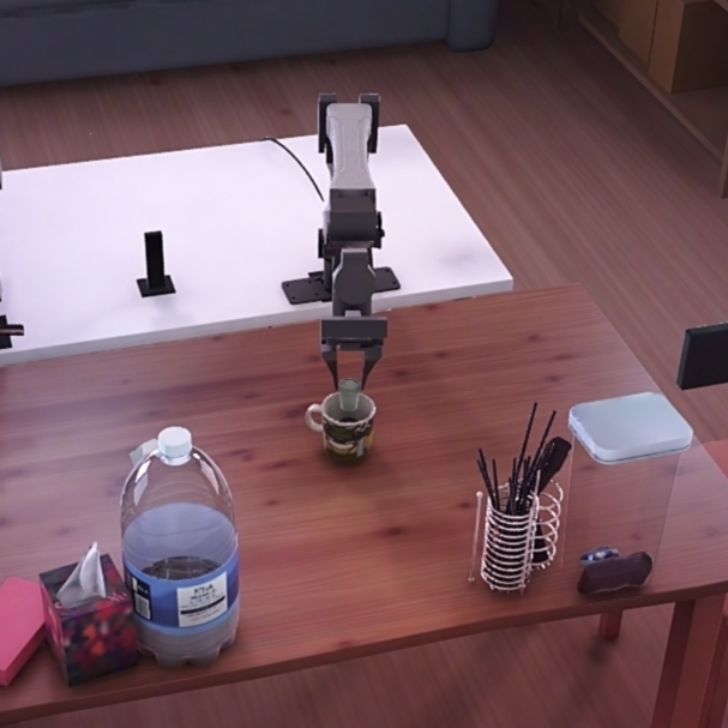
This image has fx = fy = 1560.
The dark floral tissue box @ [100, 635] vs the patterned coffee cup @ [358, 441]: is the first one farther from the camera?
no
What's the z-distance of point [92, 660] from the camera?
1.96 m
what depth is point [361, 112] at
2.30 m
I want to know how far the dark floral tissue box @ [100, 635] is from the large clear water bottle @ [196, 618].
0.12 m
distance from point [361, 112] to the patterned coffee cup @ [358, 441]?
0.49 m
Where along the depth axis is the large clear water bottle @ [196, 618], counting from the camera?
1.94 m
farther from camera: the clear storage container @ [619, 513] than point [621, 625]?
no
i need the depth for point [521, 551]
2.09 m
